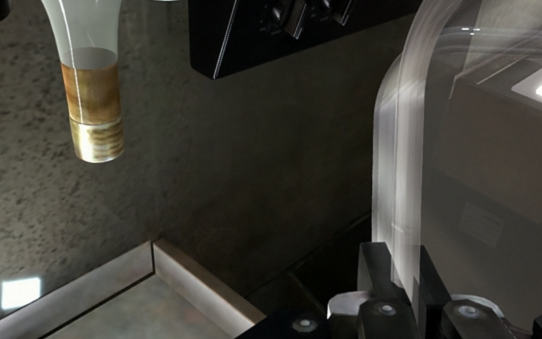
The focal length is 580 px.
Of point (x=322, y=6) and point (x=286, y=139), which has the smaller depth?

That would be point (x=322, y=6).

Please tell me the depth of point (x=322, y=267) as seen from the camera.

Maybe 1065 mm.

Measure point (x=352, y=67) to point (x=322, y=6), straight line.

325 mm

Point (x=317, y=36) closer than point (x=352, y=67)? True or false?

True.

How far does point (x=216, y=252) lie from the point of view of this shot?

Maybe 870 mm.

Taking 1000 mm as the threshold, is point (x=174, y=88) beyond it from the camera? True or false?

False.

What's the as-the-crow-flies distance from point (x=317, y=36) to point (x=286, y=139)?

Roughly 250 mm.

